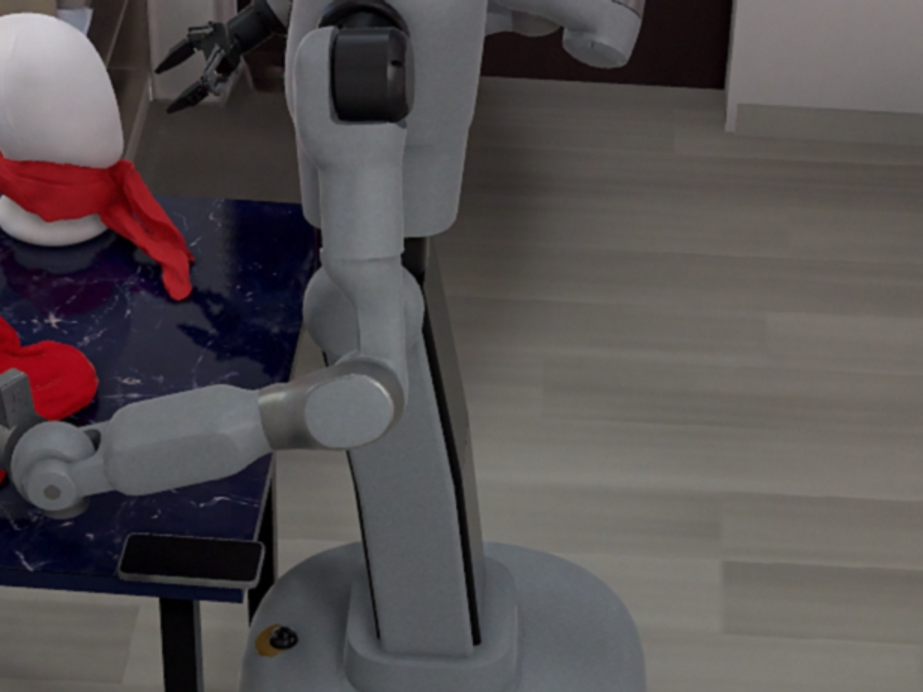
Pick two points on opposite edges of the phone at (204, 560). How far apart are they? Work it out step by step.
Actual size ~ 15.8 cm
Endpoints: (121, 555), (261, 565)
Size in pixels = sqrt((261 - 121)**2 + (565 - 555)**2) = 140 px
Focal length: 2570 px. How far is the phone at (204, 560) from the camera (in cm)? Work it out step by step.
Depth = focal length * actual size / size in pixels = 2570 * 15.8 / 140 = 290.0 cm
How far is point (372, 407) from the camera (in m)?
2.765
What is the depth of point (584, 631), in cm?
356.5
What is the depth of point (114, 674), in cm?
387.4
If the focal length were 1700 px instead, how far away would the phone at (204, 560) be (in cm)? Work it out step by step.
Depth = focal length * actual size / size in pixels = 1700 * 15.8 / 140 = 191.9 cm
